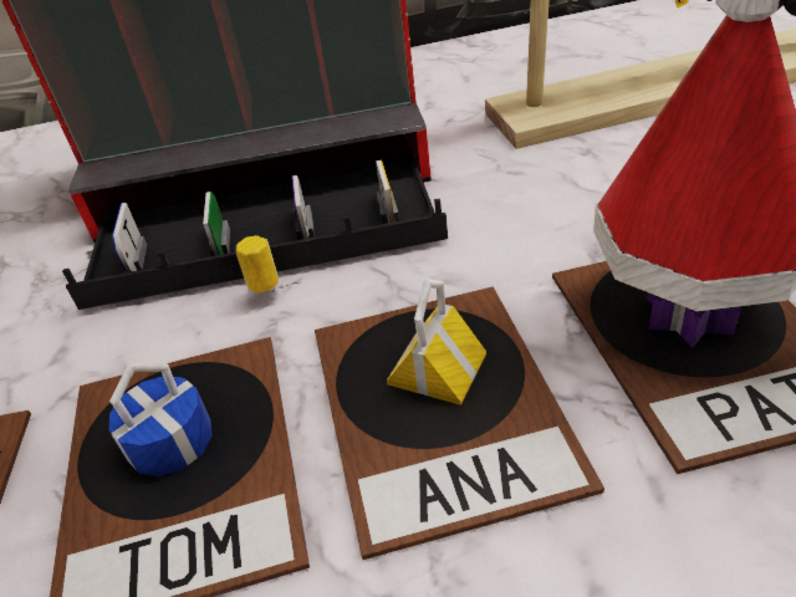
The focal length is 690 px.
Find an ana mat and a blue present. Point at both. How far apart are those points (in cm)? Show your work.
Ana mat: pixel (404, 457), depth: about 34.5 cm
Blue present: pixel (152, 438), depth: about 33.9 cm
Gap across the image: about 12.5 cm
Depth gap = 34.5 - 33.9 = 0.6 cm
Straight-line distance = sqrt(gap across the image^2 + depth gap^2) = sqrt(12.5^2 + 0.6^2) = 12.5 cm
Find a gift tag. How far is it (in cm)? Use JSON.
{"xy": [389, 204], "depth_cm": 47.6}
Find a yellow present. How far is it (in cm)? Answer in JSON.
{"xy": [443, 365], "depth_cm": 36.1}
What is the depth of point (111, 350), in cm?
43.9
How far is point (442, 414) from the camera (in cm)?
36.2
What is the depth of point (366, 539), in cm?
31.3
